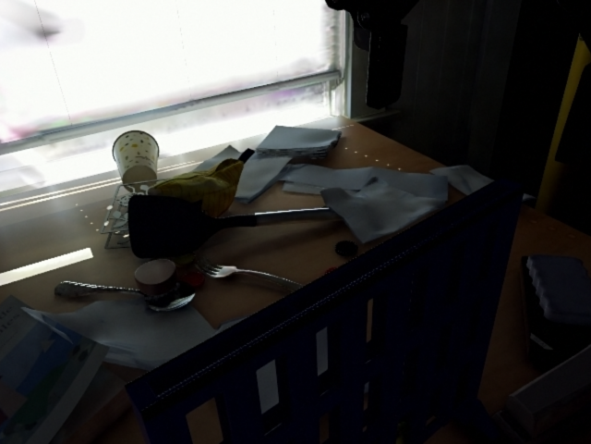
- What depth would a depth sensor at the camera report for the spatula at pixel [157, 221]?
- around 66.7 centimeters
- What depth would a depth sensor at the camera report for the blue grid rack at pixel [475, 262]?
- around 30.0 centimeters
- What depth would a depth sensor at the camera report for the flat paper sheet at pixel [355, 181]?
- around 84.2 centimeters
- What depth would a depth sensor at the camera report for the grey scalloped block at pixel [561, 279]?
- around 53.3 centimeters
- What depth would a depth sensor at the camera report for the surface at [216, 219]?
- around 66.7 centimeters
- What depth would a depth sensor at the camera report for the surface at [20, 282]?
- around 65.0 centimeters
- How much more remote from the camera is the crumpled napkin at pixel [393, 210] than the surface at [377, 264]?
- around 48.7 centimeters
